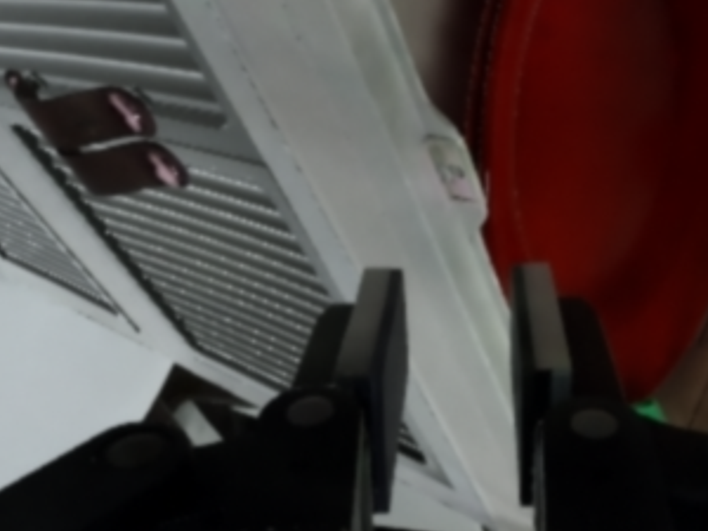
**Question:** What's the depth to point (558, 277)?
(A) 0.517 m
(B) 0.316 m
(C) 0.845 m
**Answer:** (B) 0.316 m

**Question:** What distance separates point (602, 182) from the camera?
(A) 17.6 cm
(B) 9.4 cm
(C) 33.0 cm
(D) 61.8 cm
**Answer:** (C) 33.0 cm

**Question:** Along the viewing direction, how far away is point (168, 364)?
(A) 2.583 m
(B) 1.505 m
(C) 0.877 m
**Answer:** (C) 0.877 m

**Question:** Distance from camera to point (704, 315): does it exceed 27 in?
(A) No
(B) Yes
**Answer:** (A) No

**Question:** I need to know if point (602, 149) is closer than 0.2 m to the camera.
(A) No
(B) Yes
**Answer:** (A) No

